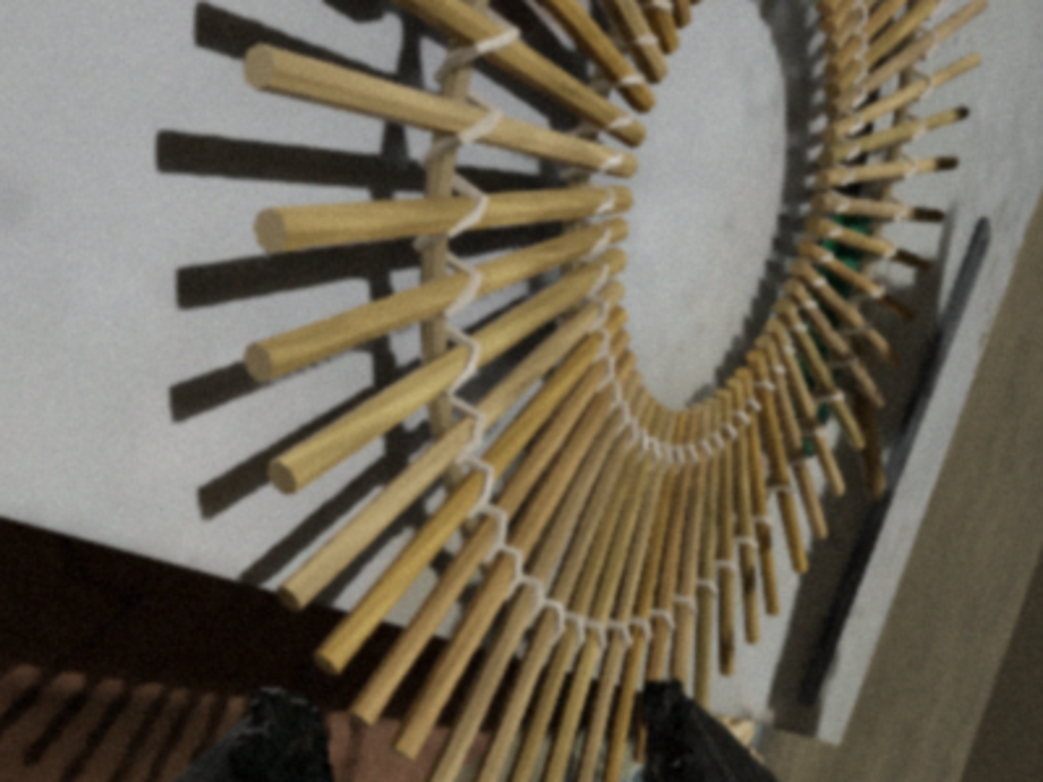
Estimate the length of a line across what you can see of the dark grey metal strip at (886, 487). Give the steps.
Physical size ≈ 26.1 cm
Edges: (804, 705), (988, 219)
Size in the image = √((988 − 804)² + (705 − 219)²) = 520 px
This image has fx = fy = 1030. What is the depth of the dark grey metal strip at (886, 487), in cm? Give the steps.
Depth = focal length × physical size / size in the image = 1030 × 26.1 / 520 = 51.7 cm
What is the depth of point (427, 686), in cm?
19.6
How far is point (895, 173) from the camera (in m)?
0.336
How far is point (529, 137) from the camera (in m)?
0.173
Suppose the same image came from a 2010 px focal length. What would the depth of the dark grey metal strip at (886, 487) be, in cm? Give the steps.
Depth = focal length × physical size / size in the image = 2010 × 26.1 / 520 = 100.9 cm
